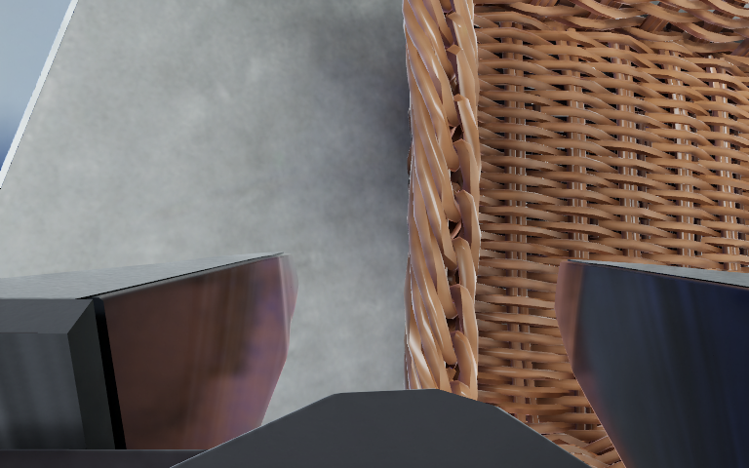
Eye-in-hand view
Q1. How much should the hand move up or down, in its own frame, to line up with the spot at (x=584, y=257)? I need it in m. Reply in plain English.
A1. The up/down move of the end effector in its own frame that lines it up with the spot at (x=584, y=257) is 0.037 metres down.

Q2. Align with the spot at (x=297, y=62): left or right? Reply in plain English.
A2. To grasp the spot at (x=297, y=62), the jaws have to slide left.

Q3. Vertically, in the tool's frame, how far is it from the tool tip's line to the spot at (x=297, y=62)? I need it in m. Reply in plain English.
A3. In the tool frame, the up-or-down offset from the tool line to the spot at (x=297, y=62) is 0.019 metres up.

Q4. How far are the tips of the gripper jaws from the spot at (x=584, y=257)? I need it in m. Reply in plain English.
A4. The distance from the fingertips to the spot at (x=584, y=257) is 0.115 metres.

